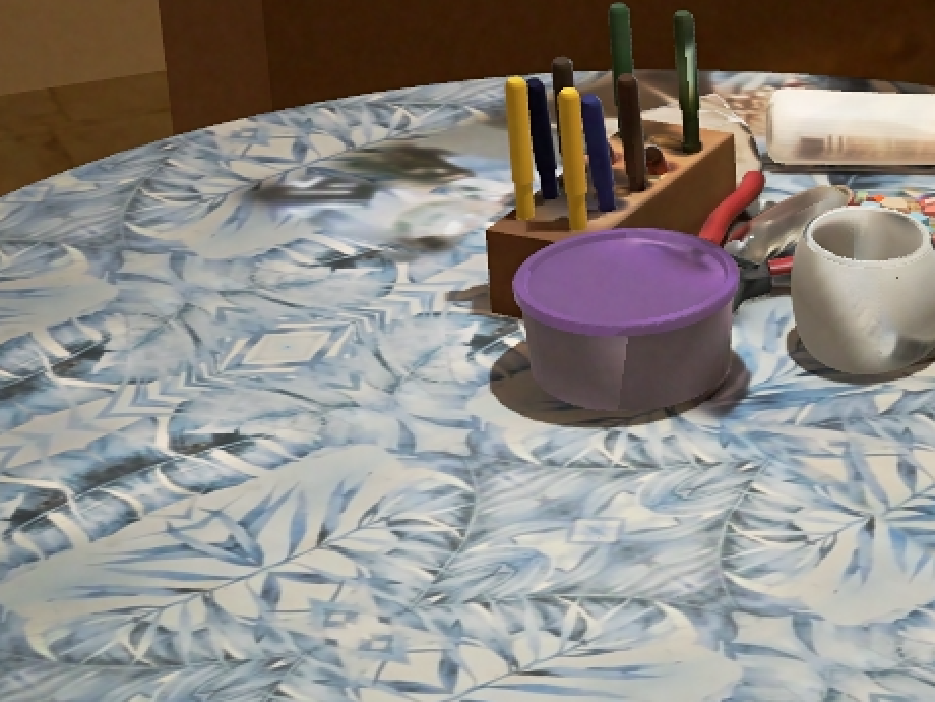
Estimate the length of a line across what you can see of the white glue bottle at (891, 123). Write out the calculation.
Actual size ≈ 5.2 cm
Edge pixels: (891, 93), (891, 164)
Apparent size = 164 − 93 = 71 px
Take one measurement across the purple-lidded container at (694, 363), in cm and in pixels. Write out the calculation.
Actual size ≈ 13.3 cm
Edge pixels: (530, 363), (729, 354)
Apparent size = √((729 − 530)² + (363 − 354)²) = 199 px
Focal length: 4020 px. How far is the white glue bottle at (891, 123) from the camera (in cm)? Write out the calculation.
Distance from the camera = focal length × actual size / apparent size = 4020 × 5.2 / 71 = 294.4 cm
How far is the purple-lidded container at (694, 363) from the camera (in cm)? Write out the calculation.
Distance from the camera = focal length × actual size / apparent size = 4020 × 13.3 / 199 = 268.7 cm
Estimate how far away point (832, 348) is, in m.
2.678
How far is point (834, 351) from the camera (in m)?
2.678
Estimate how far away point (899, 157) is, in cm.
296.6
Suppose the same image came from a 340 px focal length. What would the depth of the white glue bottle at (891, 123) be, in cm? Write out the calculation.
Distance from the camera = focal length × actual size / apparent size = 340 × 5.2 / 71 = 24.9 cm
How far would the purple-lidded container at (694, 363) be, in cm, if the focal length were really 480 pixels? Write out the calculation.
Distance from the camera = focal length × actual size / apparent size = 480 × 13.3 / 199 = 32.1 cm
